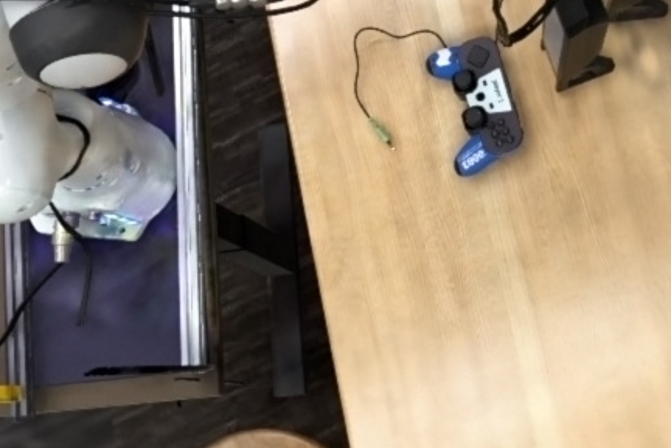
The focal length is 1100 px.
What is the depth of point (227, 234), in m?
1.83
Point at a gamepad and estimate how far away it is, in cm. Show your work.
Position in the image: (483, 78)
Edge pixels: (458, 45), (492, 163)
Apparent size = sqrt((492 - 458)^2 + (163 - 45)^2) = 123 px
True size ≈ 14.2 cm
Depth = focal length * true size / apparent size = 1100 * 14.2 / 123 = 127.0 cm
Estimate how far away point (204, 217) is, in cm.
149.0
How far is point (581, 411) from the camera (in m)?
1.20
